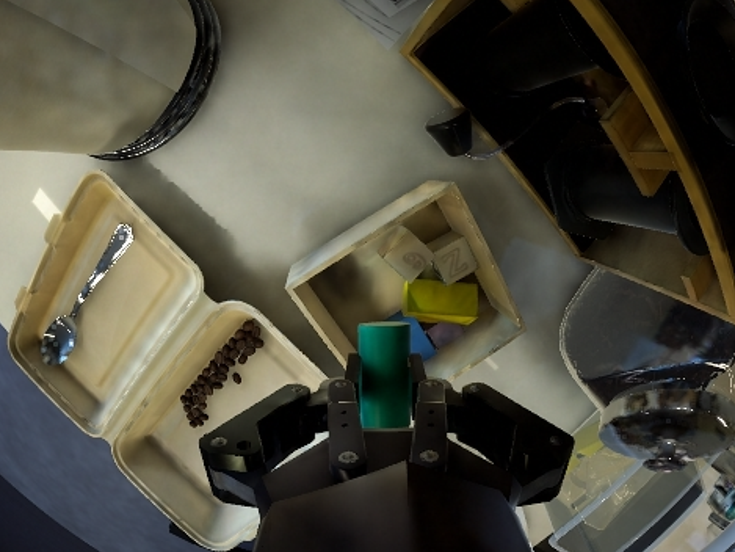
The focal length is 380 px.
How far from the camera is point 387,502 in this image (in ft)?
0.22

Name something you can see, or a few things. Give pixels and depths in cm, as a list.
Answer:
- takeout clamshell container (138,301): 28.8 cm
- yellow block (447,308): 29.6 cm

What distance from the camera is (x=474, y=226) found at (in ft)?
0.82

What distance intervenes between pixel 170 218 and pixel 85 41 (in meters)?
0.19

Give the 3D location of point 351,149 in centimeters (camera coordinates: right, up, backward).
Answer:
(-1.3, 9.9, -28.6)

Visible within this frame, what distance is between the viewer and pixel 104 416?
0.951 feet

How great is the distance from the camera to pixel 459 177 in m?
0.30

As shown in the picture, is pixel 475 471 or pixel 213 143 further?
pixel 213 143

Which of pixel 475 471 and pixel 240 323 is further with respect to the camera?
pixel 240 323

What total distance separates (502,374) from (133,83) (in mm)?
389

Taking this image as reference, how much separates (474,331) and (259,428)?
22.3 cm

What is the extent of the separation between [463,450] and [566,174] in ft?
0.80

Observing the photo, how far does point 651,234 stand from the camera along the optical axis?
0.848 feet

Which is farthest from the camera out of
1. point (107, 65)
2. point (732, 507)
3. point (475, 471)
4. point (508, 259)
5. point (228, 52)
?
point (732, 507)

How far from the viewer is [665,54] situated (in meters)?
0.10

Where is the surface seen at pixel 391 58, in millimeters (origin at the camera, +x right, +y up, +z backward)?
(18, 174, -270)

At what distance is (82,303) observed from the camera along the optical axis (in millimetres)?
272

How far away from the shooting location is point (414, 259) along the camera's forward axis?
279mm
